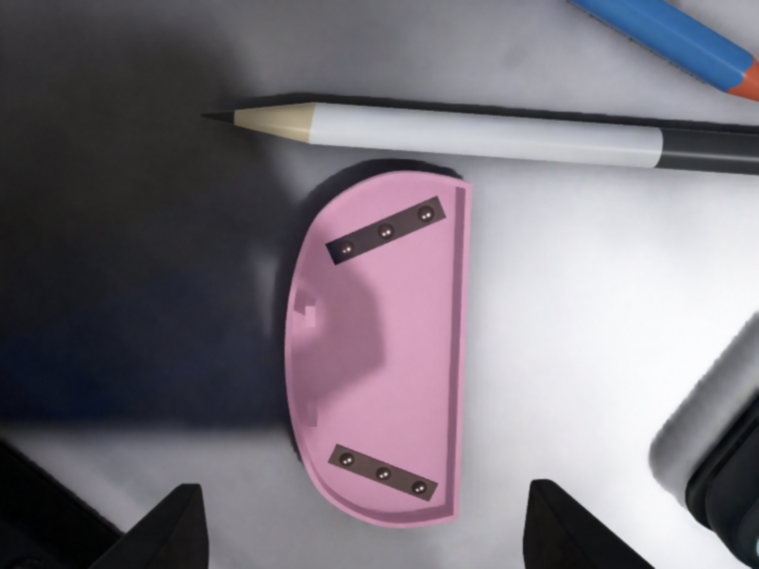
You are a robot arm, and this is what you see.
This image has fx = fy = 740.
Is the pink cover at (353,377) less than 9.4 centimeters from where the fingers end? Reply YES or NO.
YES
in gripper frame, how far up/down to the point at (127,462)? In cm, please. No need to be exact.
down 2
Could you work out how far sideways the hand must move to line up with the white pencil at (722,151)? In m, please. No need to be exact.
right 0.06
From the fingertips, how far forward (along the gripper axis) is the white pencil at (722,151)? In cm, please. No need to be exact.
4
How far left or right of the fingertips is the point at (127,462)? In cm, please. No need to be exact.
left 5
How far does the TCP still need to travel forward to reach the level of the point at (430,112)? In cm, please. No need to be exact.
5
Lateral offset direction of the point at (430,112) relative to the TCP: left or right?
right
